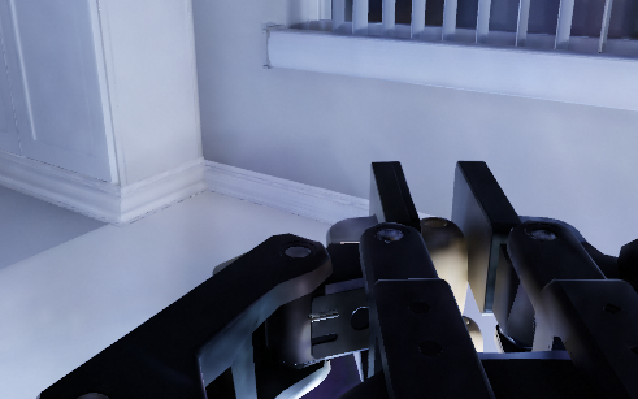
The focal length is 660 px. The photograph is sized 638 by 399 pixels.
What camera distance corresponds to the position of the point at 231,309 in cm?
10.2

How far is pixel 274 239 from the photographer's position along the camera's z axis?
12.2 centimetres

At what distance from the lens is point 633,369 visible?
8.4cm

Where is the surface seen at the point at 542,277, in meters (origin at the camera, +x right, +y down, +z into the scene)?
(0.036, 0.013, 0.110)

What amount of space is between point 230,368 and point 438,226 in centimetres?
7.1

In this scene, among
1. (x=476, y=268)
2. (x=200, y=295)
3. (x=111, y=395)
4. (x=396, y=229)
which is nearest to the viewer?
(x=111, y=395)

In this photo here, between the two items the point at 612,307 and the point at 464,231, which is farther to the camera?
the point at 464,231

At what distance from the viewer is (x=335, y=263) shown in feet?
0.410

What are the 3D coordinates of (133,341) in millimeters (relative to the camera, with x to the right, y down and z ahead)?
(-27, 21, 94)

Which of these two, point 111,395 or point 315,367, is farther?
point 315,367

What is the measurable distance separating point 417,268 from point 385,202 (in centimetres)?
3.3

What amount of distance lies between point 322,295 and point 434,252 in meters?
0.041

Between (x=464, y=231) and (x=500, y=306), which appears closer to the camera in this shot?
(x=500, y=306)

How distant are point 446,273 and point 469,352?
65 mm

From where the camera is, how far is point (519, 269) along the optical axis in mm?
119

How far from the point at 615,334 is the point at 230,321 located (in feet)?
0.175

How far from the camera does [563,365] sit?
9.6cm

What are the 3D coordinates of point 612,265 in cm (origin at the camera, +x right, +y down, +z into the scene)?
(5.4, 1.2, 12.5)

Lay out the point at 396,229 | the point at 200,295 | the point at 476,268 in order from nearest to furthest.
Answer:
the point at 200,295
the point at 396,229
the point at 476,268

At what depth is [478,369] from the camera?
0.272 ft

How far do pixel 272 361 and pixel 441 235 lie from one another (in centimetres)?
4.9

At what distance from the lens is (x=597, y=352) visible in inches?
3.44

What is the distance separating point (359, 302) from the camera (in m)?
0.120
